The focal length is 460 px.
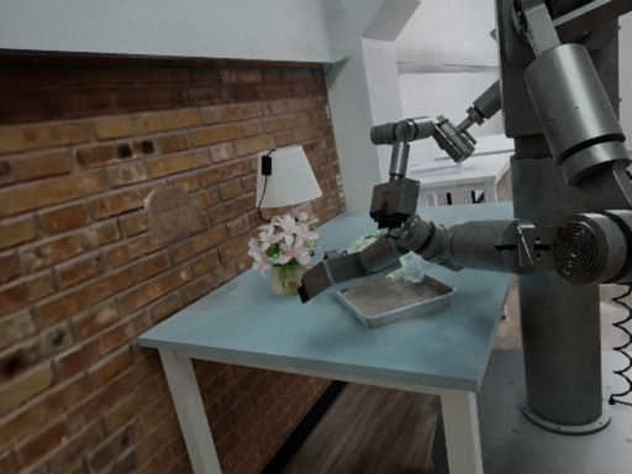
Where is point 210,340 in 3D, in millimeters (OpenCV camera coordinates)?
(-237, 232, 1025)

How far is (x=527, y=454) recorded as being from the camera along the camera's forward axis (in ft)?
3.153

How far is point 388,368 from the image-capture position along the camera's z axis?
78.7 cm

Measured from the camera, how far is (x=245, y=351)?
3.103 feet

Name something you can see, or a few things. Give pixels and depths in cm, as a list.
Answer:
- potted pink flowers (285, 267): 117.8 cm

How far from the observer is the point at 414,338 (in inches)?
34.23

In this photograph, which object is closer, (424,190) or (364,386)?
(364,386)

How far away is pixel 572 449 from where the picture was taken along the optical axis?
95.3 cm

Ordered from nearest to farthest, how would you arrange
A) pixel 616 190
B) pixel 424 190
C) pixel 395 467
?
1. pixel 616 190
2. pixel 395 467
3. pixel 424 190

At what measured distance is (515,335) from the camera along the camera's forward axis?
7.300 feet

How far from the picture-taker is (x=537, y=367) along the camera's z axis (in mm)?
1008

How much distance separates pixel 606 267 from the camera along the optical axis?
1.297ft

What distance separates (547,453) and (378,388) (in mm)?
1091

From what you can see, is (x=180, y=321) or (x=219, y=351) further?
(x=180, y=321)

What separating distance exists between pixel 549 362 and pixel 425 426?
866mm

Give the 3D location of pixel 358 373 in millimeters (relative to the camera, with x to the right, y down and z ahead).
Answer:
(77, 246, 821)

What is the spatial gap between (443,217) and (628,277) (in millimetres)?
1293

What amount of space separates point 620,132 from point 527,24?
0.561 ft
